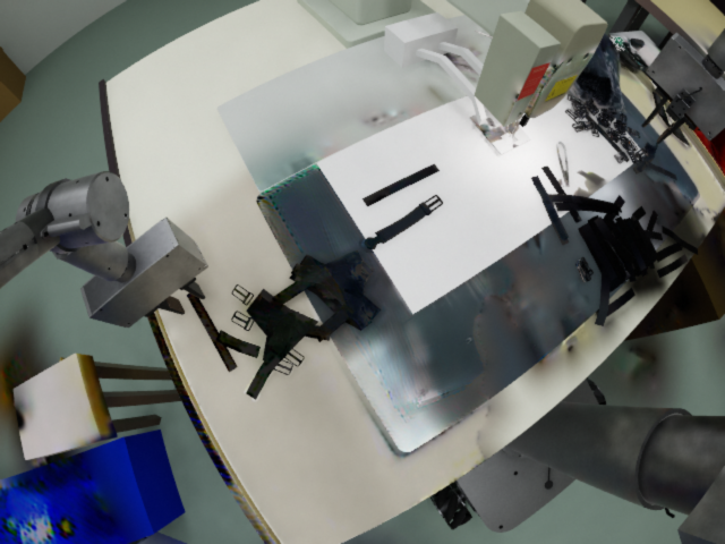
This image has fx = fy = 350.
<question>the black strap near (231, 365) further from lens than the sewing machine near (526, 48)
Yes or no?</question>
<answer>Yes</answer>
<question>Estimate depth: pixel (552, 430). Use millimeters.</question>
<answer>Approx. 591 mm</answer>
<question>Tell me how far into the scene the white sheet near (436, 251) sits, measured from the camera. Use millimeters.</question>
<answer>Approx. 544 mm</answer>
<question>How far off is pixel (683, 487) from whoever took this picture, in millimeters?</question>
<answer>Approx. 237 mm</answer>
